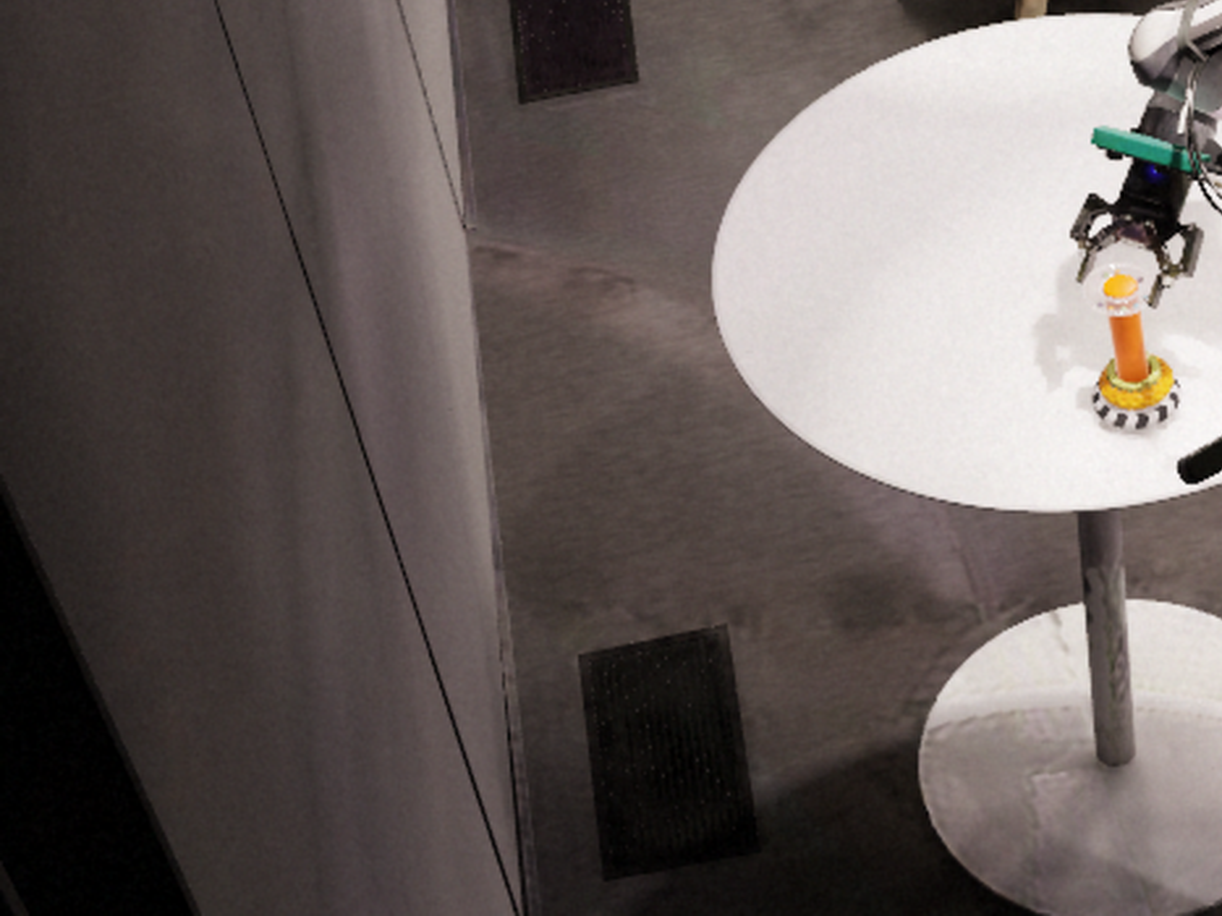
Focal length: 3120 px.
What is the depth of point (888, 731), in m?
4.78
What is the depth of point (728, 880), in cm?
461.0
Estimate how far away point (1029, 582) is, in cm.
495.6
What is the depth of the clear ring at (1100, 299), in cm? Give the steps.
True size ≈ 7.7 cm
Opposite edges: (1083, 289), (1150, 289)
Size in pixels = 1150 - 1083 = 67 px
Distance from the camera = focal length · true size / size in pixels = 3120 · 7.7 / 67 = 358.6 cm
